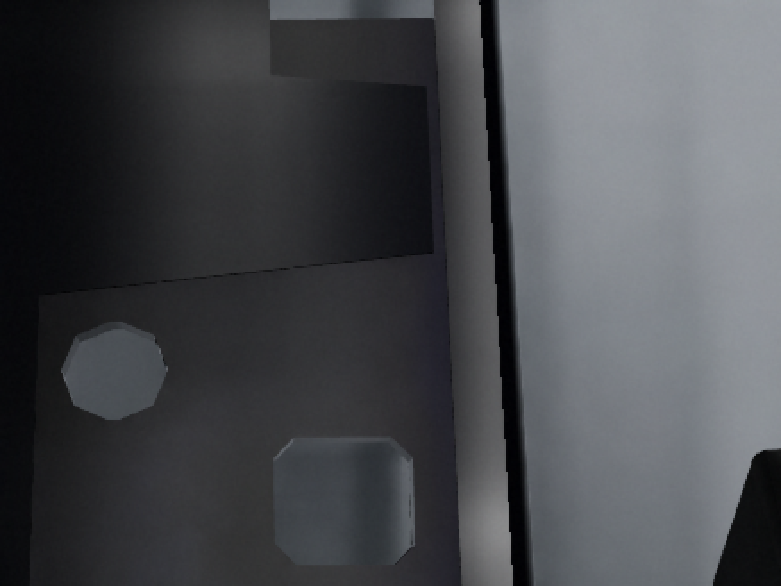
the surface at column 626, row 181 forward distance from tips along the tool axis (mm) ... 122
hand lateral shift for the surface at column 626, row 181 (mm; positive means right) ... 77
sideways move to the surface at column 596, row 188 (mm; use signs: + is right) ... 72
